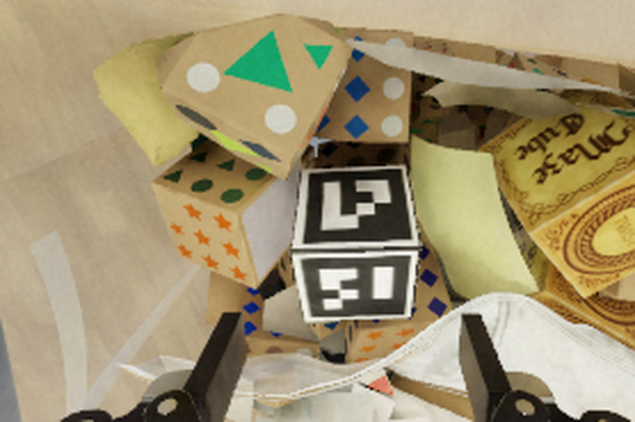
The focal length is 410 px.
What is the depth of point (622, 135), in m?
0.152
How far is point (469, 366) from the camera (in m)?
0.137
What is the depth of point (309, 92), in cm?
16.5
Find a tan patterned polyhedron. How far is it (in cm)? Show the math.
Position in the image: (227, 87)
Opposite edges: (187, 38), (326, 111)
Apparent size = sqrt((326 - 187)^2 + (111 - 38)^2) = 157 px
Actual size: about 6.1 cm
Distance = focal length * actual size / apparent size = 410 * 6.1 / 157 = 15.9 cm
